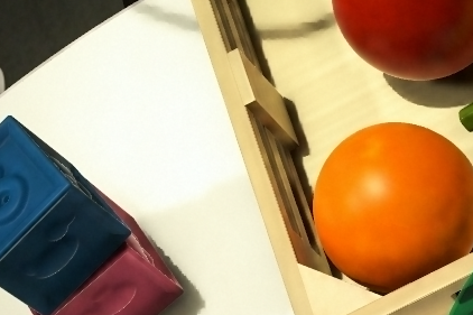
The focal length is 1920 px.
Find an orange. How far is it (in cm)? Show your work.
Location: (407, 197)
Opposite edges: (319, 239), (471, 163)
Span in the image = sqrt((471 - 319)^2 + (239 - 163)^2) = 170 px
Real span ≈ 7.1 cm
Depth = focal length * real span / span in the image = 1920 * 7.1 / 170 = 80.2 cm
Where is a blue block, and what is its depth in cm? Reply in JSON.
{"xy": [18, 238], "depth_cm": 80.9}
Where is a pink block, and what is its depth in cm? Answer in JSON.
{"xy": [141, 275], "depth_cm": 87.3}
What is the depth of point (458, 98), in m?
0.869
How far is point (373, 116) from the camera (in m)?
0.884
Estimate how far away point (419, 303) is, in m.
0.781
